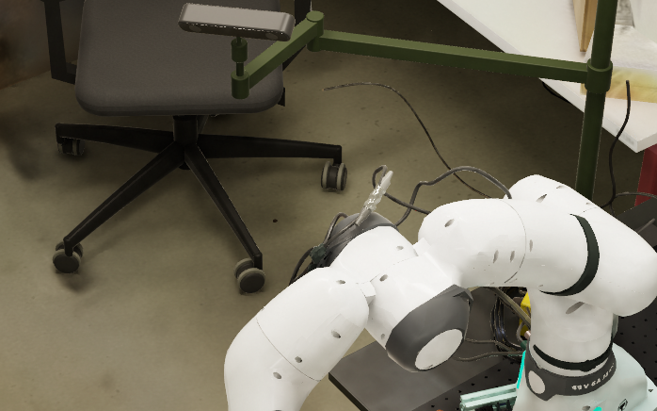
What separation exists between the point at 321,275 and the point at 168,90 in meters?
1.848

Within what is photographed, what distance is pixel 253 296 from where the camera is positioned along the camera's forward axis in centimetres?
416.9

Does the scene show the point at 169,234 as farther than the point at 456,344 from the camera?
Yes

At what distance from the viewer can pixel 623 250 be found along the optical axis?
2.394 meters

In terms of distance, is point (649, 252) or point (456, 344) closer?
point (456, 344)

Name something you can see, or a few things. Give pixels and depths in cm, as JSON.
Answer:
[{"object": "chair", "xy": [154, 68], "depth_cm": 404.9}]

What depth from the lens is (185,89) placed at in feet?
13.104

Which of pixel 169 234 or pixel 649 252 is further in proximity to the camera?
pixel 169 234

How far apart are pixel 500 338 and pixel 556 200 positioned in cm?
42.8

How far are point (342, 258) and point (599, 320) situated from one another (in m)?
0.448

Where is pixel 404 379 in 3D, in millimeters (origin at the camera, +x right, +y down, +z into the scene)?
(114, 262, 2822)

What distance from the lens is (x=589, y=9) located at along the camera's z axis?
3579 millimetres

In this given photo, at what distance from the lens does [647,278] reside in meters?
2.394

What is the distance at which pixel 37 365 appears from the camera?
4006 mm

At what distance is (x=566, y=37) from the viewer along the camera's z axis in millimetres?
3679

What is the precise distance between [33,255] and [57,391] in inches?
17.46

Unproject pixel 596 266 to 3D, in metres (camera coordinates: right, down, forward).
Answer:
(0.341, 0.077, 2.380)

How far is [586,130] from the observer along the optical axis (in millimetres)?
2906
